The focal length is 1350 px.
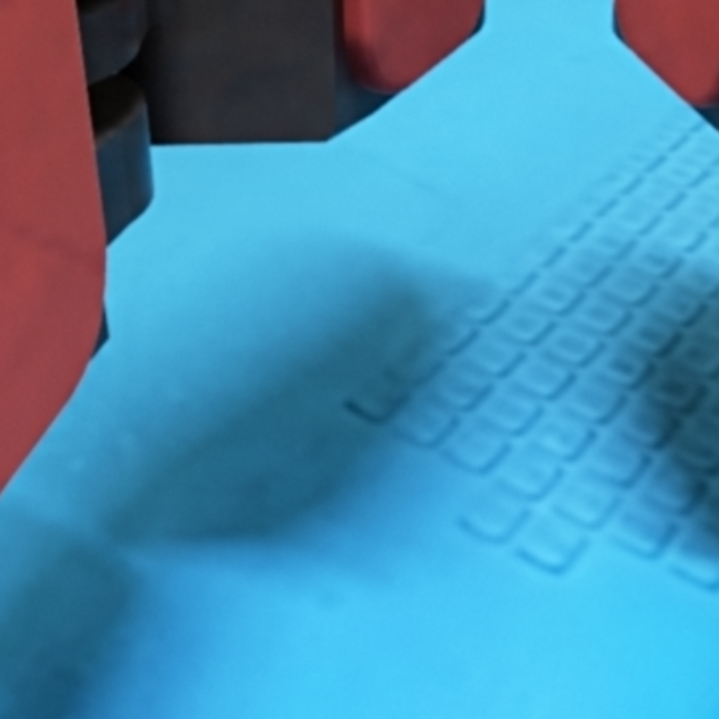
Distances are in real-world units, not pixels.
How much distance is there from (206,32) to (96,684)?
0.247 feet

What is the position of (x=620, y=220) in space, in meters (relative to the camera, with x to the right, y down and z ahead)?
(0.043, -0.023, 0.217)

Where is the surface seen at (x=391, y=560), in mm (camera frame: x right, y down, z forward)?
(4, 24, 166)

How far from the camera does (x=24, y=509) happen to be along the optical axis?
6.97 inches

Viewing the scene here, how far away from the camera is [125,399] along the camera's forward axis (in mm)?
191

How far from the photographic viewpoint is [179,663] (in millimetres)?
157

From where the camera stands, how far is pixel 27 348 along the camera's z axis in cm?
8.2

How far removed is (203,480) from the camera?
7.03 inches

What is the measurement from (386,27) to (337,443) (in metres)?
0.07

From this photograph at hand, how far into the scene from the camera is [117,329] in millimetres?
203

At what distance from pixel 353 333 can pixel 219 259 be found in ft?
0.10

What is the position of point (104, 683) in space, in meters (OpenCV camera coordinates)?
(-0.027, 0.035, 0.156)

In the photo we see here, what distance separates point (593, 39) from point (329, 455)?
0.411 feet

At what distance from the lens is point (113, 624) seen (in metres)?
0.16

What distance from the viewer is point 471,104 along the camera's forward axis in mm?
248

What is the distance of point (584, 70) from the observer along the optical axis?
0.838ft
